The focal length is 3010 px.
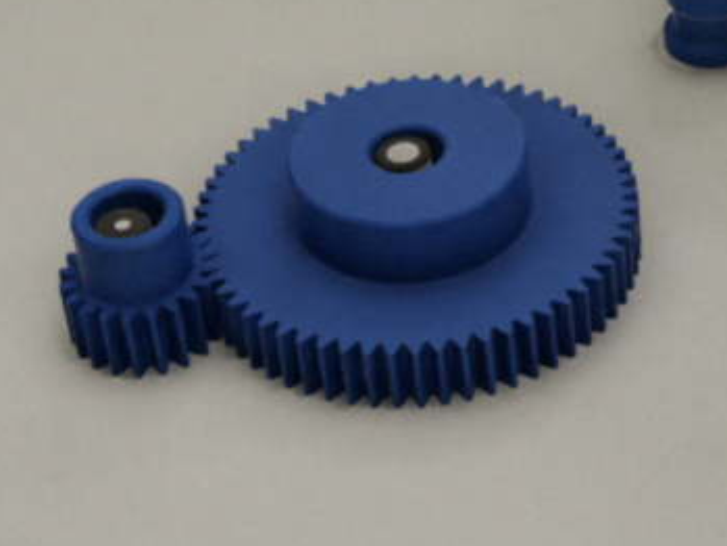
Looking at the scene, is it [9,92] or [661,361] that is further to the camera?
[9,92]

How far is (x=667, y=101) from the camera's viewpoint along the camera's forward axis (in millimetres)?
448

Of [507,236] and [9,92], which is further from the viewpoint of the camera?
[9,92]

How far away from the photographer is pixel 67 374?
0.415 meters

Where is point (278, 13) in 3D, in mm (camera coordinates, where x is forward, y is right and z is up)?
(476, -14, 41)

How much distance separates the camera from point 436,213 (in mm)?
401

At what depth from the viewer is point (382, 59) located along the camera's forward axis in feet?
1.522

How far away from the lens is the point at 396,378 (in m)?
0.399

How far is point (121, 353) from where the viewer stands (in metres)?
0.412

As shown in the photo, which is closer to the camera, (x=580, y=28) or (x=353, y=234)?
(x=353, y=234)

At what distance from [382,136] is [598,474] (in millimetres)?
60

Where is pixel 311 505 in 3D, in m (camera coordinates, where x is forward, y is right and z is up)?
(0.390, -0.007, -0.030)

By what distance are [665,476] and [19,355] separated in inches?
3.69

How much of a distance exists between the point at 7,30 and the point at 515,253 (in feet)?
0.366

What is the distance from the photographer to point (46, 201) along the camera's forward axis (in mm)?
446

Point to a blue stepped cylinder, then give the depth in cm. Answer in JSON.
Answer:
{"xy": [700, 34], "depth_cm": 45.1}

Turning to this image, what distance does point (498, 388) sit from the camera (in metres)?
0.403

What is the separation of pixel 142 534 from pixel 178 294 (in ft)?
0.121
